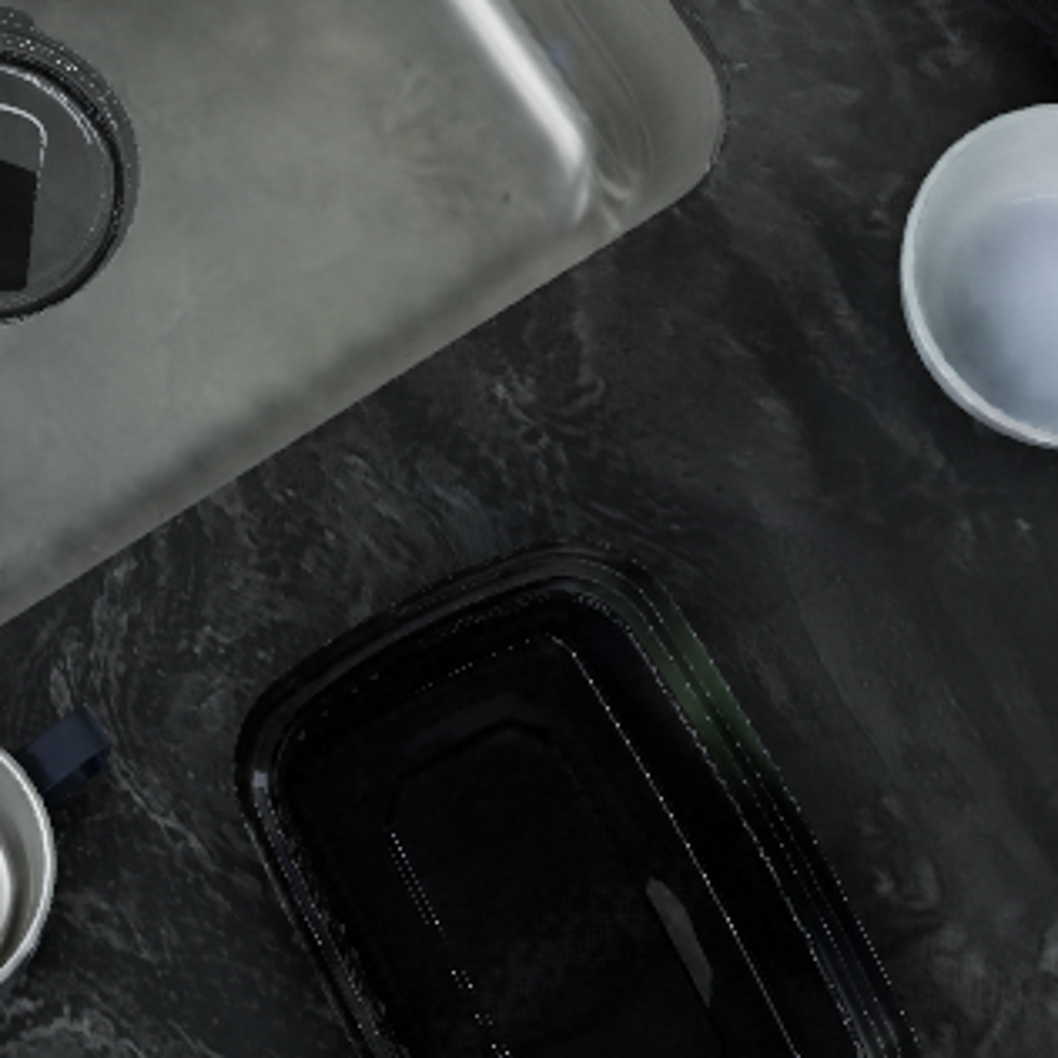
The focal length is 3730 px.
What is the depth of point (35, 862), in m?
1.132
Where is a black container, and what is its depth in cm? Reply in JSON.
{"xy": [446, 758], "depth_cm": 120.4}
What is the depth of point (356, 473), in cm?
122.9
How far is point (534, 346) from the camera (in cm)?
124.8
